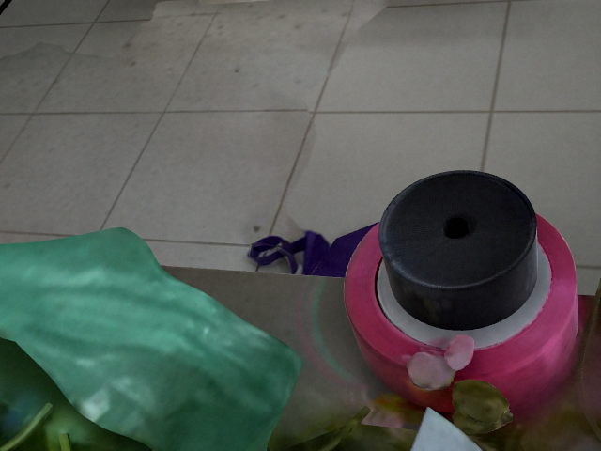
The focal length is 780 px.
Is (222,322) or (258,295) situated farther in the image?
(258,295)

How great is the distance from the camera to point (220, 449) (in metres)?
0.206

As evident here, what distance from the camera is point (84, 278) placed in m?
0.187

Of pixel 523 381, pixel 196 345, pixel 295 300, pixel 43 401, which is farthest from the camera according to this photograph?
pixel 295 300

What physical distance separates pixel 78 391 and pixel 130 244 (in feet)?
0.138

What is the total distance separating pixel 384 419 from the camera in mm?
267

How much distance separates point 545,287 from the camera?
0.257m

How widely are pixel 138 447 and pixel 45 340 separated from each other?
43 millimetres

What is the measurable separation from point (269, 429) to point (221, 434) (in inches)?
0.51

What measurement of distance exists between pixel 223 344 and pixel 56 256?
0.162 feet

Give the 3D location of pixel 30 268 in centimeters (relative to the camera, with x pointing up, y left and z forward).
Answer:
(-1.0, 6.2, 17.8)

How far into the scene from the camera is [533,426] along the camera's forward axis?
0.253 metres

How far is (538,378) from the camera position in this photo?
0.253 m

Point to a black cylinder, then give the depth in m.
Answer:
(434,265), 0.246 m

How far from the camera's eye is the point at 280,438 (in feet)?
0.893

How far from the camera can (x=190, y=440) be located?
8.13 inches

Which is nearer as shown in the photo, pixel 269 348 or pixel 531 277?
pixel 269 348

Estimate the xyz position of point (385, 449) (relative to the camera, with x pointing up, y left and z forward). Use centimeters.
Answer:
(-7.0, -2.7, 24.4)
